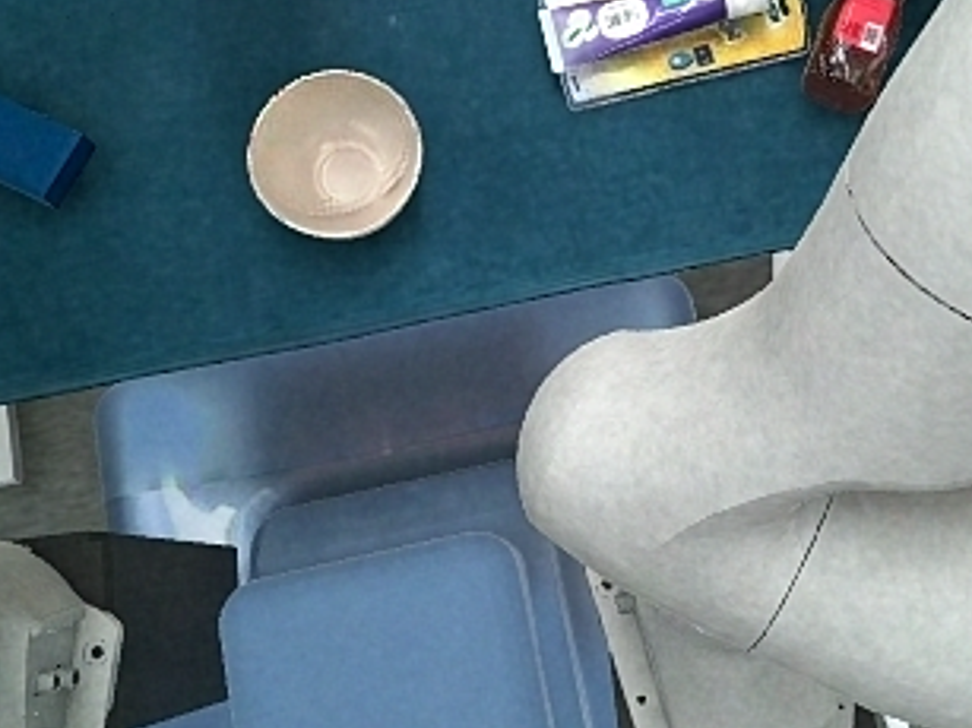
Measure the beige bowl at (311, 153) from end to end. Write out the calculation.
Real size ≈ 12.0 cm
Opposite edges: (275, 216), (397, 95)
Size in pixels = √((397 - 275)² + (216 - 95)²) = 172 px
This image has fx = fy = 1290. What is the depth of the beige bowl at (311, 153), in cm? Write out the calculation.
Depth = focal length × real size / size in pixels = 1290 × 12.0 / 172 = 90.0 cm
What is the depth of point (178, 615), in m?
1.063
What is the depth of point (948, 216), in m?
0.377
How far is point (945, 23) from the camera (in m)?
0.379
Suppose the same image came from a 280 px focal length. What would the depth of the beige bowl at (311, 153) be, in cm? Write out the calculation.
Depth = focal length × real size / size in pixels = 280 × 12.0 / 172 = 19.5 cm
